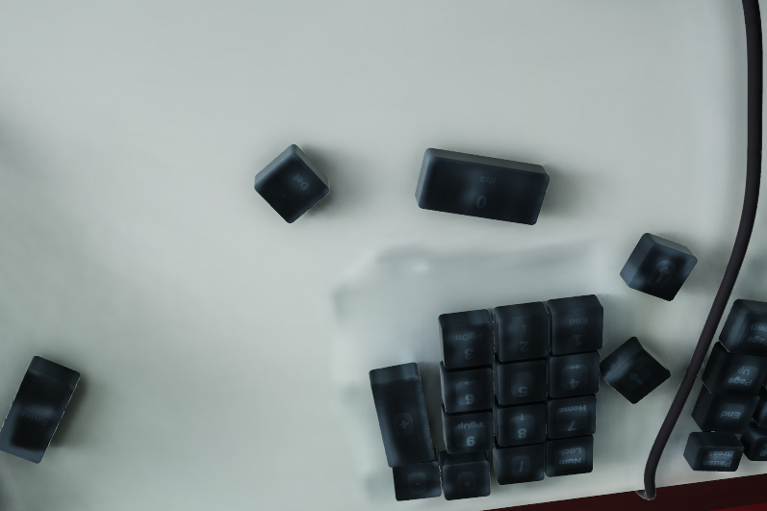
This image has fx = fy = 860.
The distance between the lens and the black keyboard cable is 22 centimeters.
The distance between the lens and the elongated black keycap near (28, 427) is 28 centimeters.
